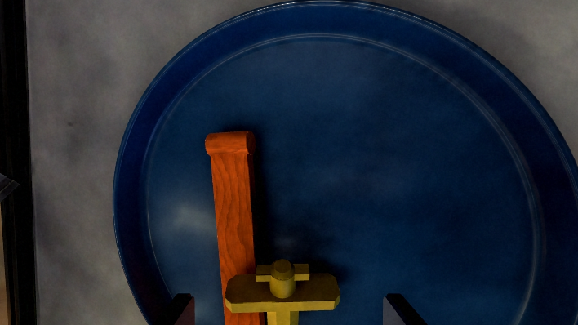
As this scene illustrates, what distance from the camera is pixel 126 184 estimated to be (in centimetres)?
16.7

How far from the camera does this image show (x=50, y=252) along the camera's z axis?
23.5cm

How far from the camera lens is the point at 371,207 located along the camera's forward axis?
13.5 cm

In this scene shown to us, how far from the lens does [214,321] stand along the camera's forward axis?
17.6cm

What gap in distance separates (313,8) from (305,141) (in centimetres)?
6.4

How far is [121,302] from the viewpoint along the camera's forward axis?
0.22 meters

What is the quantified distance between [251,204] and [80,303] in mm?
230

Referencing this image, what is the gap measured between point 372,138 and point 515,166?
63 millimetres

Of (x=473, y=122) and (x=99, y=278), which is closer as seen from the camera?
(x=473, y=122)

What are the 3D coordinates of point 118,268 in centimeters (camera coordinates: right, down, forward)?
(-14.9, 9.2, 21.2)

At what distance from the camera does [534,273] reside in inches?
4.65

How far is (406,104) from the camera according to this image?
0.408 feet

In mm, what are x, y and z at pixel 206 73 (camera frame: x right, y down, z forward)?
(-50, -54, 151)

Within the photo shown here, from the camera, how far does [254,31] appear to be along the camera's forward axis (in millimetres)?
132

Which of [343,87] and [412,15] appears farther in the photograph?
[343,87]

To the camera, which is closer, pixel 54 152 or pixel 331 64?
pixel 331 64

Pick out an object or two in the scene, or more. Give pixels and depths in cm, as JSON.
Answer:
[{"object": "yellow cross-shaped block", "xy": [278, 282], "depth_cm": 12.5}]

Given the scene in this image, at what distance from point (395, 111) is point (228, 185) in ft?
0.33
